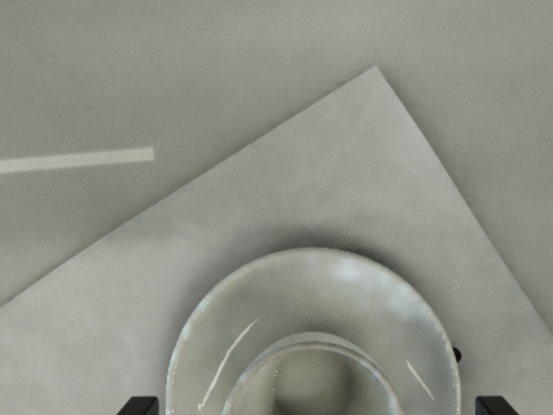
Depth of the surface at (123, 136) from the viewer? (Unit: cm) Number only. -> 23.0
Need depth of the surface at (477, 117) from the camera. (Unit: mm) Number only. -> 219
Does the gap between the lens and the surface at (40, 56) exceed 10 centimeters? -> Yes
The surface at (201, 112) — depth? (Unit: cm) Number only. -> 22.7
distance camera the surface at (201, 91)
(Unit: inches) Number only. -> 8.9
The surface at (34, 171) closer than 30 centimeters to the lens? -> Yes
